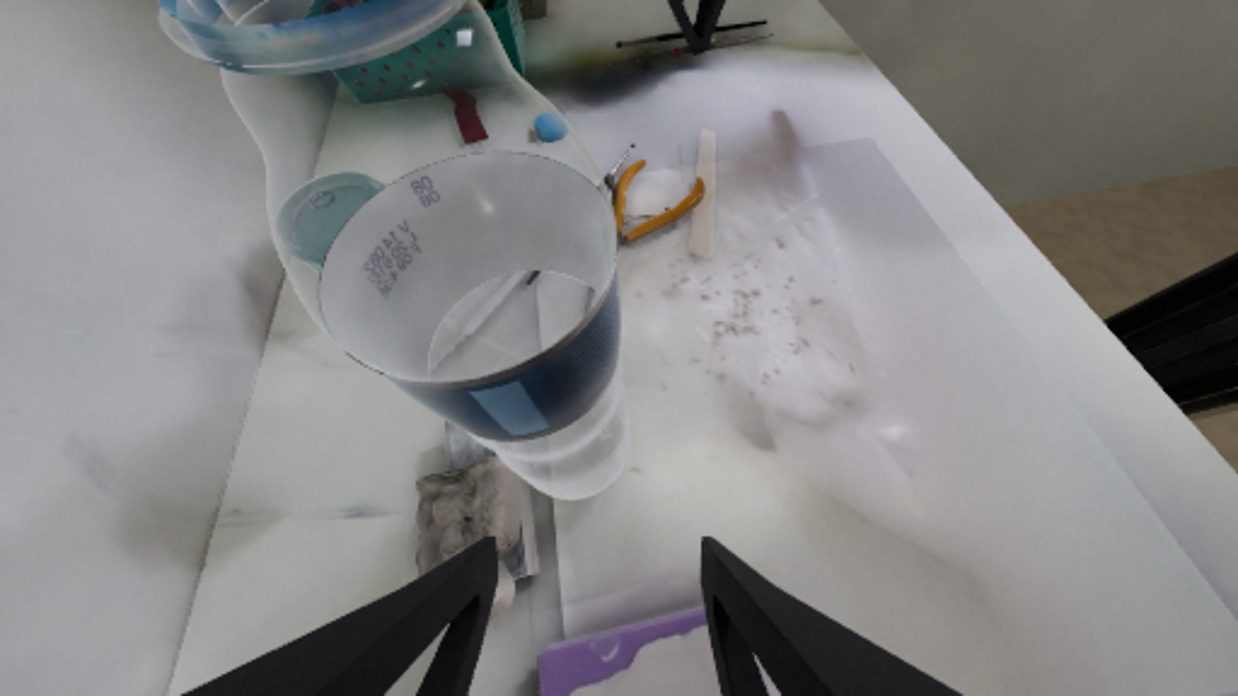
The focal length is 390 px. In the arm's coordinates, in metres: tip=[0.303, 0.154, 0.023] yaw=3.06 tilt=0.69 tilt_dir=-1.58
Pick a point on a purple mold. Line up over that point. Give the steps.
Purple mold: pixel (574, 673)
Where the gripper would land: (619, 554)
Error right in the picture ≈ -0.017 m
Error up in the picture ≈ -0.045 m
Picture right, in the arm's axes = (cos(yaw), sin(yaw)) = (cos(3.06), sin(3.06)) = (-0.997, 0.082)
Picture up, in the arm's axes = (-sin(yaw), cos(yaw)) = (-0.082, -0.997)
Move = error right · picture right + error up · picture up = -0.017 · (-0.997, 0.082) + (-0.045) · (-0.082, -0.997) = (0.021, 0.043) m
New position = tip + move = (0.303, 0.154) + (0.021, 0.043) = (0.324, 0.197) m
Length of the move = √(0.021² + 0.043²) = 0.048 m
Lined up already (within 0.02 m)? 0.048 ≥ 0.02, so no
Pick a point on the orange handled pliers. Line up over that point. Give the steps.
Orange handled pliers: pixel (670, 216)
Where the gripper would land: (619, 554)
Error right in the picture ≈ 0.040 m
Error up in the picture ≈ 0.226 m
Picture right, in the arm's axes = (cos(yaw), sin(yaw)) = (cos(3.06), sin(3.06)) = (-0.997, 0.082)
Picture up, in the arm's axes = (-sin(yaw), cos(yaw)) = (-0.082, -0.997)
Move = error right · picture right + error up · picture up = 0.040 · (-0.997, 0.082) + 0.226 · (-0.082, -0.997) = (-0.058, -0.222) m
New position = tip + move = (0.303, 0.154) + (-0.058, -0.222) = (0.245, -0.068) m
Length of the move = √((-0.058)² + (-0.222)²) = 0.229 m
Lined up already (within 0.02 m)? 0.229 ≥ 0.02, so no
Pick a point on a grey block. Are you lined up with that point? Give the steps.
Grey block: pixel (528, 559)
Where the gripper would land: (619, 554)
Error right in the picture ≈ -0.042 m
Error up in the picture ≈ -0.002 m
Picture right, in the arm's axes = (cos(yaw), sin(yaw)) = (cos(3.06), sin(3.06)) = (-0.997, 0.082)
Picture up, in the arm's axes = (-sin(yaw), cos(yaw)) = (-0.082, -0.997)
Move = error right · picture right + error up · picture up = -0.042 · (-0.997, 0.082) + (-0.002) · (-0.082, -0.997) = (0.042, -0.001) m
New position = tip + move = (0.303, 0.154) + (0.042, -0.001) = (0.345, 0.153) m
Length of the move = √(0.042² + (-0.001)²) = 0.042 m
Lined up (within 0.02 m)? 0.042 ≥ 0.02, so no
